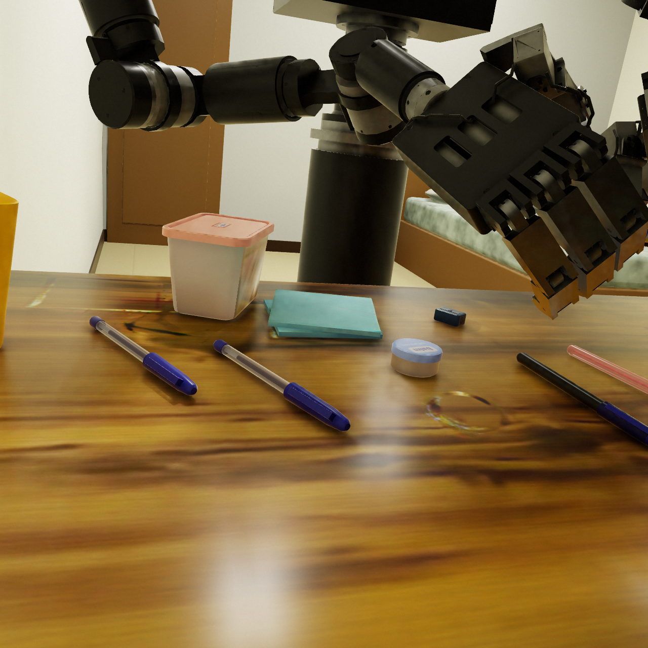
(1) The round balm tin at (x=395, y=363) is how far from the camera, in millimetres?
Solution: 459 millimeters
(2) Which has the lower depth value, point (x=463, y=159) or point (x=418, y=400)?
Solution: point (x=418, y=400)
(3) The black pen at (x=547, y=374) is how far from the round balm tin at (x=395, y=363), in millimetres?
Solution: 119 millimeters
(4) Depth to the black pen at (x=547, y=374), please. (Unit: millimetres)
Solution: 472 millimeters
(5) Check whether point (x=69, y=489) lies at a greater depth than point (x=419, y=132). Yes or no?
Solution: no
